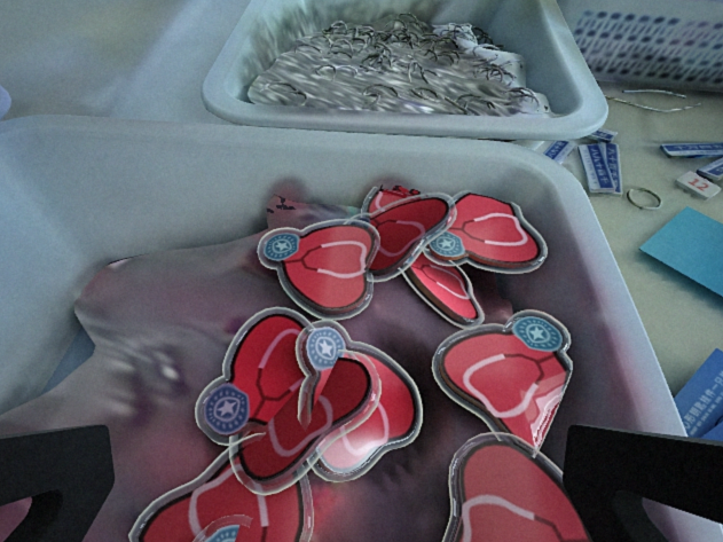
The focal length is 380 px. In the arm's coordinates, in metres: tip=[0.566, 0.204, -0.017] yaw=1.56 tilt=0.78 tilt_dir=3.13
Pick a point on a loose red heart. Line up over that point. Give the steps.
Loose red heart: pixel (229, 406)
Where the gripper would land: (341, 497)
Offset right in the picture ≈ -0.038 m
Offset up in the picture ≈ 0.027 m
Picture right, in the arm's axes = (cos(yaw), sin(yaw)) = (cos(1.56), sin(1.56)) = (0.011, 1.000)
Picture up, in the arm's axes = (-sin(yaw), cos(yaw)) = (-1.000, 0.011)
Move = offset right × picture right + offset up × picture up = -0.038 × (0.011, 1.000) + 0.027 × (-1.000, 0.011) = (-0.027, -0.038) m
Target = tip + move = (0.566, 0.204) + (-0.027, -0.038) = (0.539, 0.166) m
Length of the move = √((-0.027)² + (-0.038)²) = 0.047 m
Lined up before moving (within 0.02 m)? 0.047 ≥ 0.02, so no
